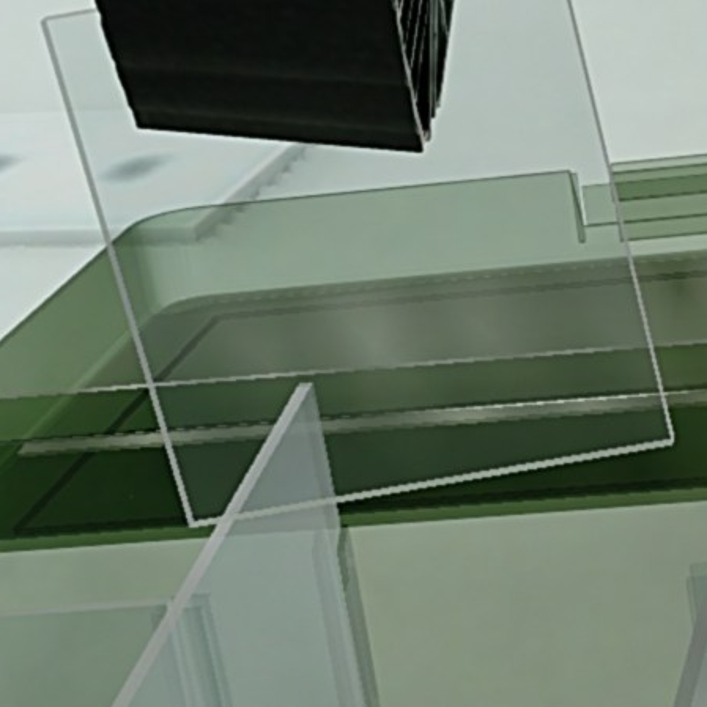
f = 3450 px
Taking depth into account, the spot at pixel (624, 92) and the spot at pixel (392, 87) are 34.6 cm apart.
As the crow flies, the spot at pixel (131, 70) to the spot at pixel (287, 137) is 1.5 cm.
Relative to the camera, the spot at pixel (5, 46) sits at a depth of 74.2 cm.
